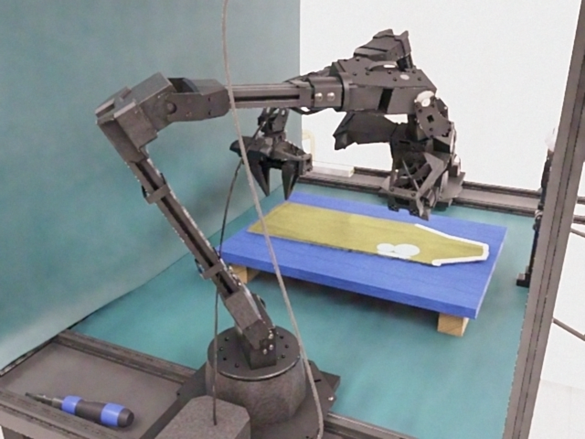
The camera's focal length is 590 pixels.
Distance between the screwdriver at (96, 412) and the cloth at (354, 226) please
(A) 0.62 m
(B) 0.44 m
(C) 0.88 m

(A) 0.62 m

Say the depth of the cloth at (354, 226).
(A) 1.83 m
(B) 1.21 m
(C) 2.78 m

(B) 1.21 m

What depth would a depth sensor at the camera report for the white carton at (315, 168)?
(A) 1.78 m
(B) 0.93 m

(A) 1.78 m

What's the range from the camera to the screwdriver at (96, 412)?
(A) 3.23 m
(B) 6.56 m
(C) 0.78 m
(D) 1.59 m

(C) 0.78 m

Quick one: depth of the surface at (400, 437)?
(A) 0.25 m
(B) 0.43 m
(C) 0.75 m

(C) 0.75 m

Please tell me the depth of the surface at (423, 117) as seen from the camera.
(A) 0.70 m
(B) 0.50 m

(A) 0.70 m

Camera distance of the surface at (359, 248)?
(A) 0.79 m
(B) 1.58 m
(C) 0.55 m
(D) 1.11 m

(D) 1.11 m

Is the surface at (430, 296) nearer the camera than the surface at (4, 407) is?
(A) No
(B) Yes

(A) No

